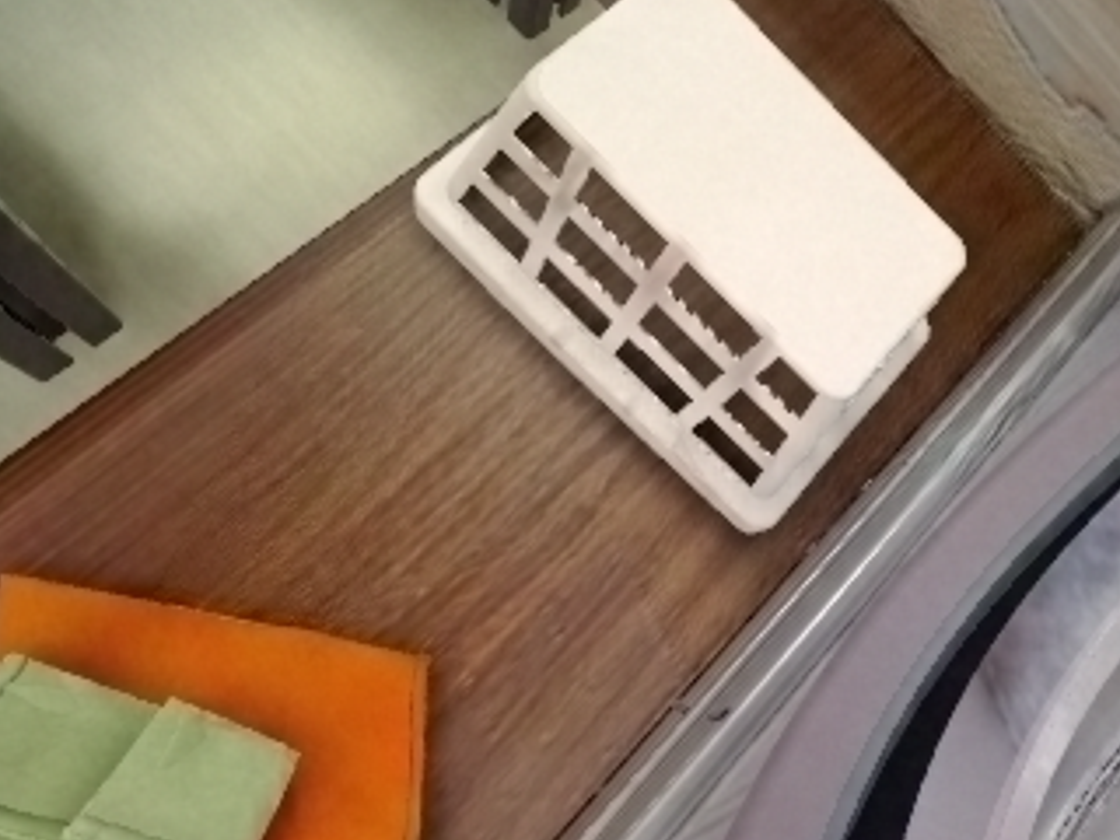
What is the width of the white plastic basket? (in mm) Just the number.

132

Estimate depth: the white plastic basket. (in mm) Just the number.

194

